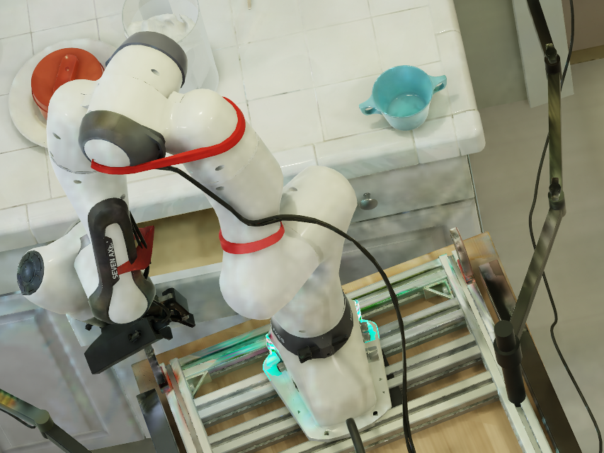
Where along the depth axis is the blue cup at <398, 92>, counting from the camera?
A: 4.39 metres
B: 8.70 metres
A
How far back from the lens is pixel <390, 72>?
A: 4.36 metres
B: 3.04 metres
A
Is pixel <301, 425> less than 2 metres out from the lens?
A: Yes
B: No
B
